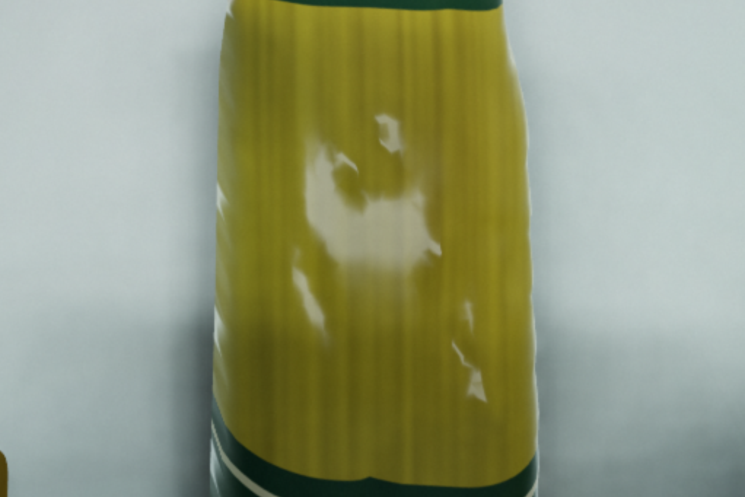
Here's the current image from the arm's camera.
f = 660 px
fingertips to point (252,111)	left by 26 mm / up by 59 mm / forward by 74 mm
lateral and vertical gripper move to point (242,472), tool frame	left by 27 mm / down by 25 mm
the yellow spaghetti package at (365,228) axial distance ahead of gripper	66 mm
